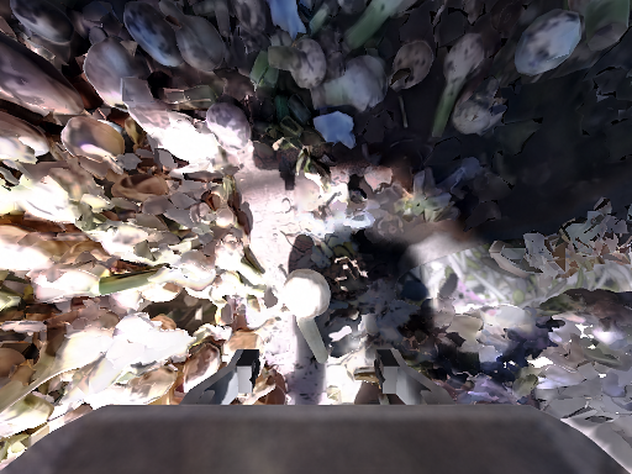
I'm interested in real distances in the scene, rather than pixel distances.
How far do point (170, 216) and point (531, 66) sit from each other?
0.469m

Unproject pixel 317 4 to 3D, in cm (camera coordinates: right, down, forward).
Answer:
(0.2, -28.0, 23.5)

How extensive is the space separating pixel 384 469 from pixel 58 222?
313 millimetres

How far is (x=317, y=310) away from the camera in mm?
245

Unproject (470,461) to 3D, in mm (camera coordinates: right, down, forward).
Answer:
(50, 73, 64)

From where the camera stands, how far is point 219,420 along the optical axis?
7.5 cm

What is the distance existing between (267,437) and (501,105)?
369 mm

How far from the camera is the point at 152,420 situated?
0.075 m

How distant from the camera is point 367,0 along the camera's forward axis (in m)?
0.231

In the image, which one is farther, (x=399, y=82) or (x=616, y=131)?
(x=616, y=131)

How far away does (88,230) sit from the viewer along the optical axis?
16.2 cm

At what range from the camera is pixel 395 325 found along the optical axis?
295 millimetres

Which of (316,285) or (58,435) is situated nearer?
(58,435)

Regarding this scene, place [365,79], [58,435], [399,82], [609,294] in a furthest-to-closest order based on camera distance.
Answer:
[609,294] → [365,79] → [399,82] → [58,435]

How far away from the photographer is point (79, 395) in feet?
0.568

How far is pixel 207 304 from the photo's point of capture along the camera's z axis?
0.289 metres

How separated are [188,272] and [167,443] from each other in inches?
7.39
